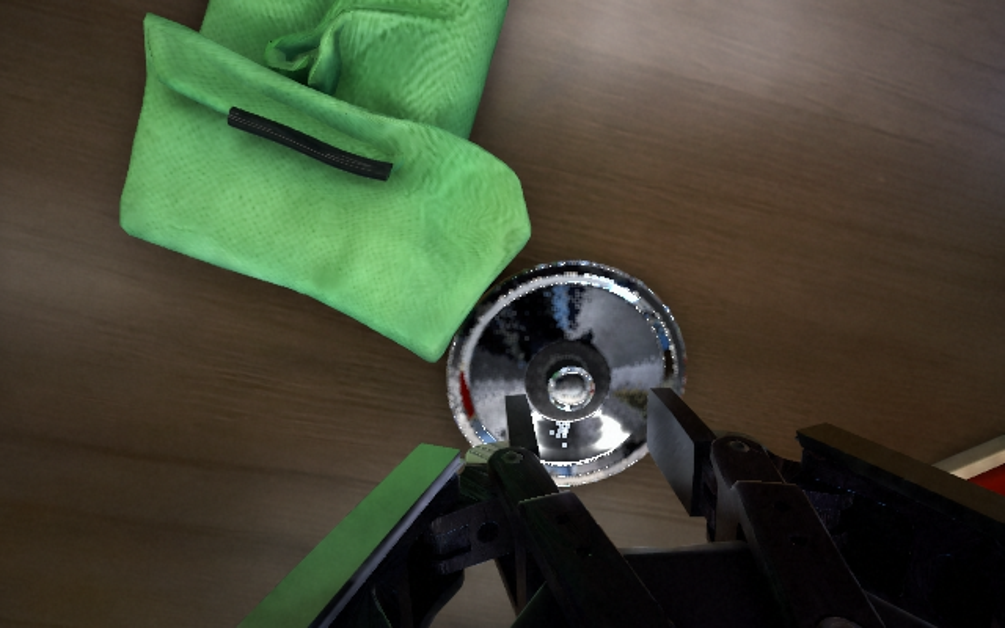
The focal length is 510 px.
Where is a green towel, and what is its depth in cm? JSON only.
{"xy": [387, 215], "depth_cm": 17.1}
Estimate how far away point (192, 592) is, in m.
0.234
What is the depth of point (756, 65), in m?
0.184
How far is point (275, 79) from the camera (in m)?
0.155
